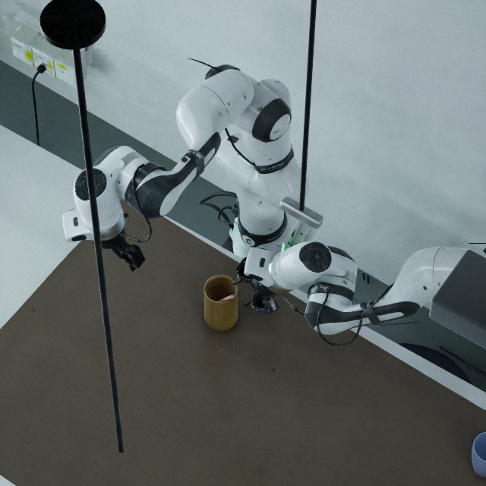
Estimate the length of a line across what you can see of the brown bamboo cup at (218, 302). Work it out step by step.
Physical size ≈ 7.9 cm
Opposite edges: (204, 302), (237, 302)
Size in pixels = 237 − 204 = 33 px
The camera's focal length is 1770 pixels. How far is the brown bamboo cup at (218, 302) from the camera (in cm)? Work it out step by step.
Depth = focal length × physical size ÷ size in pixels = 1770 × 7.9 ÷ 33 = 423.7 cm
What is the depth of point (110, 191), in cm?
363.3
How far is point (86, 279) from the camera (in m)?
4.37
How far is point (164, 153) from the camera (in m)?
5.51
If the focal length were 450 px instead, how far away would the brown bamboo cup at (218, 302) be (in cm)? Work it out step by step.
Depth = focal length × physical size ÷ size in pixels = 450 × 7.9 ÷ 33 = 107.7 cm
